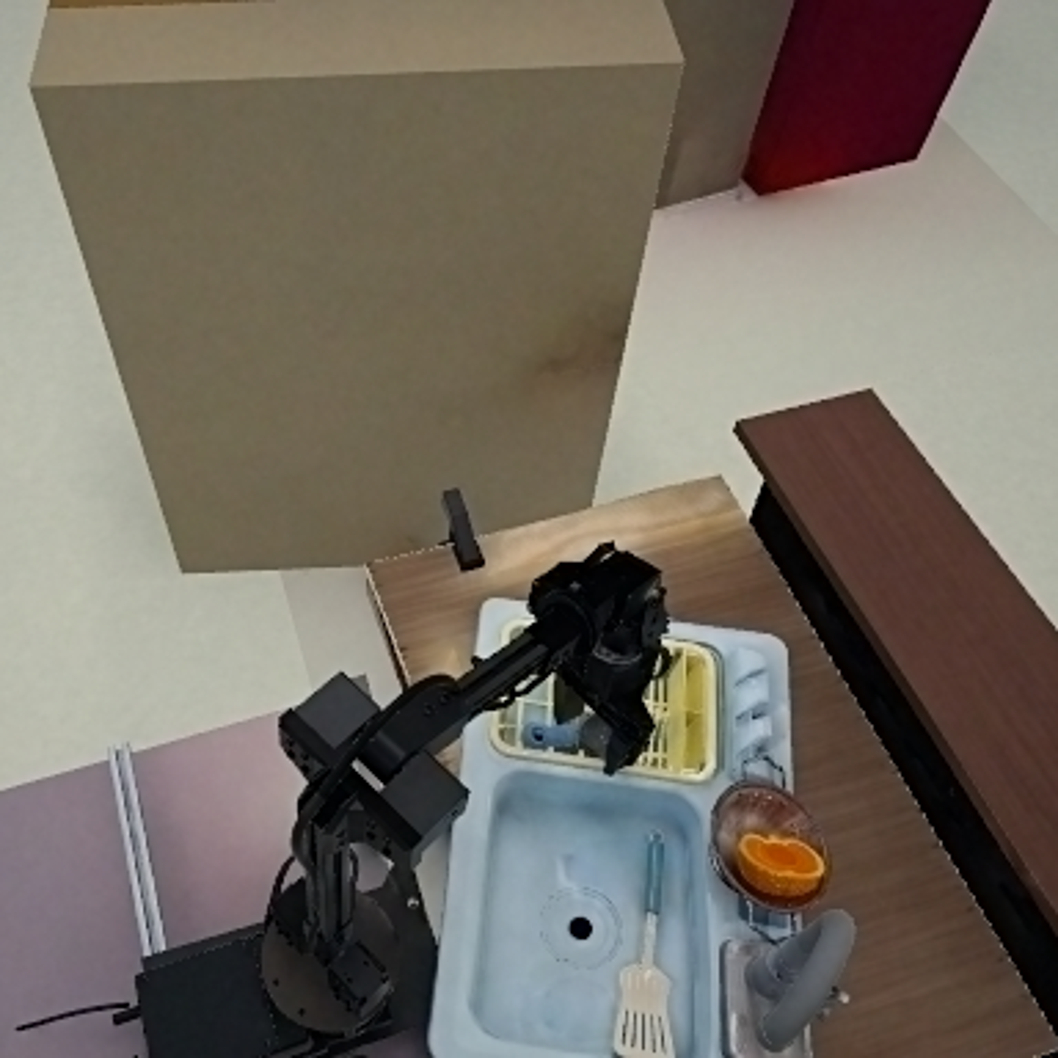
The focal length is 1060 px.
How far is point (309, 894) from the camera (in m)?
0.675
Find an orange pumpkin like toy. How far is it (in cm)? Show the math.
Location: (775, 877)
Opposite edges: (739, 865), (823, 865)
Size in the image = 823 - 739 = 84 px
True size ≈ 6.2 cm
Depth = focal length * true size / size in the image = 1060 * 6.2 / 84 = 78.2 cm
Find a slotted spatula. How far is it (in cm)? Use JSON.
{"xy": [640, 993], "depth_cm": 82.8}
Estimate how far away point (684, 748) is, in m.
0.873
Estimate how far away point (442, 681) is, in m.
0.579
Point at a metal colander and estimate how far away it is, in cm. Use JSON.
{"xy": [772, 814], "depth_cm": 83.7}
